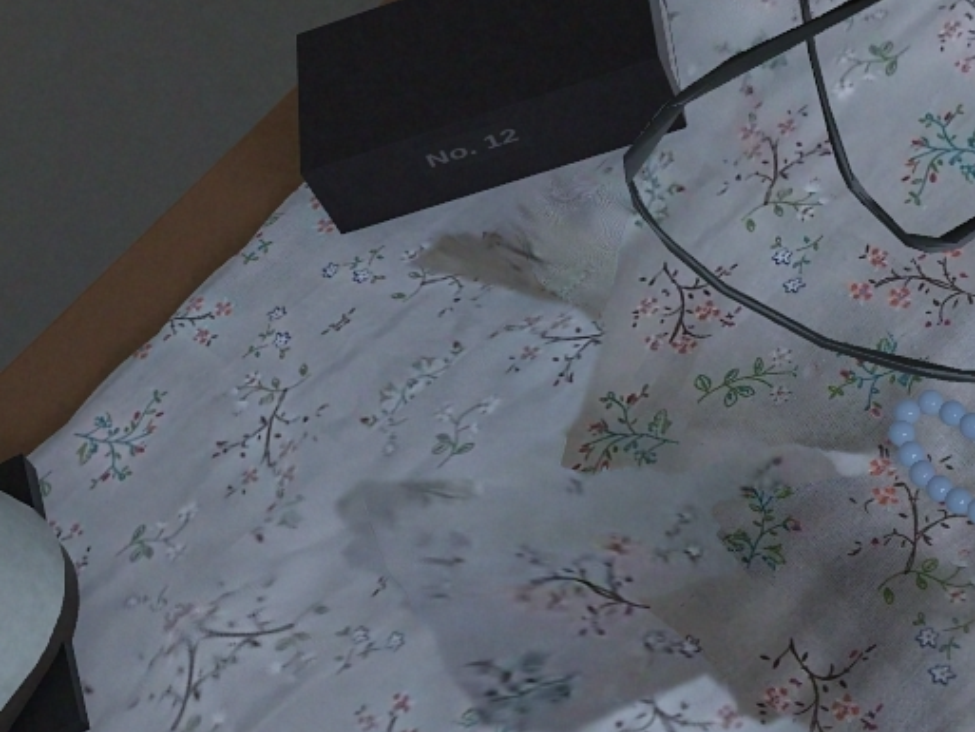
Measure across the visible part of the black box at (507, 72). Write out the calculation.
Real size ≈ 19.1 cm
Opposite edges: (298, 138), (668, 23)
Size in pixels = √((668 − 298)² + (138 − 23)²) = 387 px
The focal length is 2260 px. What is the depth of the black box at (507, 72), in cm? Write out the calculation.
Depth = focal length × real size / size in pixels = 2260 × 19.1 / 387 = 111.5 cm
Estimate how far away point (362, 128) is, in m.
1.101
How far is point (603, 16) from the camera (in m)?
1.094
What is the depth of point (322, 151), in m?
1.100
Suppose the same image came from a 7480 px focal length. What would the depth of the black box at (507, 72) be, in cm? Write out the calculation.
Depth = focal length × real size / size in pixels = 7480 × 19.1 / 387 = 369.2 cm
